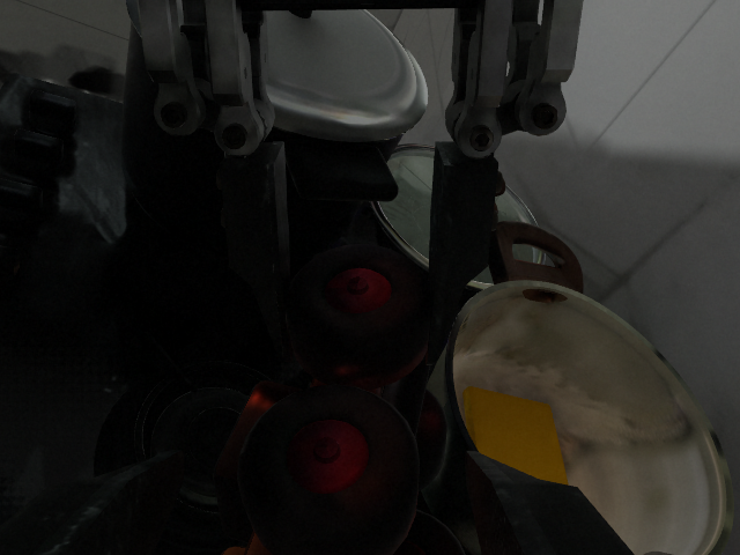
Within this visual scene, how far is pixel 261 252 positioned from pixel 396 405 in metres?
0.059

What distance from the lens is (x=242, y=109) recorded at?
128mm

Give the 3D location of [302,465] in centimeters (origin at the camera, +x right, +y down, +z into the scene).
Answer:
(-1.4, 4.0, 12.8)

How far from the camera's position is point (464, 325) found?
41.2 cm

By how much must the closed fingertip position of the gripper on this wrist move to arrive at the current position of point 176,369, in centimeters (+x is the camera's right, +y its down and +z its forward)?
(-11.6, 1.7, 25.2)

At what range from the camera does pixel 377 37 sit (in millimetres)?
455

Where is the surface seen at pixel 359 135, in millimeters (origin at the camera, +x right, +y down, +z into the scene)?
(-7, -90, 385)

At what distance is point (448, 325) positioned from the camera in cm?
15.9

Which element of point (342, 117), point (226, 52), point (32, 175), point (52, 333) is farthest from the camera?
point (32, 175)

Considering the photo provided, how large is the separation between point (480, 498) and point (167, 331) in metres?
0.385

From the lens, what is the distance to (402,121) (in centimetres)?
41.6

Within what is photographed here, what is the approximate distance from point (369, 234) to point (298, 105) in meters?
0.261

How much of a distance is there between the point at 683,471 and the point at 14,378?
45.5 cm

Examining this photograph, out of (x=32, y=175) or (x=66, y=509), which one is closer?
(x=66, y=509)

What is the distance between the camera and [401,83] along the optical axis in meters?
0.433

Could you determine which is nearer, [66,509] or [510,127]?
[66,509]

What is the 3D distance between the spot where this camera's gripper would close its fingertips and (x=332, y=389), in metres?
0.017

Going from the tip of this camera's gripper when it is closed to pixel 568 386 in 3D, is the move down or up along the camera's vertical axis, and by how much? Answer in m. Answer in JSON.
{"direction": "down", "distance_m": 0.045}

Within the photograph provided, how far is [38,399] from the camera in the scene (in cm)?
39.0

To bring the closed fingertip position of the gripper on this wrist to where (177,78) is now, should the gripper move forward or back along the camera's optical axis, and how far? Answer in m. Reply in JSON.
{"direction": "back", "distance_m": 0.019}

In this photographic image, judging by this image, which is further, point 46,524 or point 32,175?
point 32,175

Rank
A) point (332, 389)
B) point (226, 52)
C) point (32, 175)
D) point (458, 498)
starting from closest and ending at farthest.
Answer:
1. point (226, 52)
2. point (332, 389)
3. point (458, 498)
4. point (32, 175)

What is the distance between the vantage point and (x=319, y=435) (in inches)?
5.23

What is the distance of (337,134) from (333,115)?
0.042ft

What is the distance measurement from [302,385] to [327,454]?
1.116 ft

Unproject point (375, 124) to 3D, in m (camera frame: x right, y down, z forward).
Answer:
(0.003, -0.101, 0.397)

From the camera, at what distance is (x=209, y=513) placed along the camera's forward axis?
35.4 cm
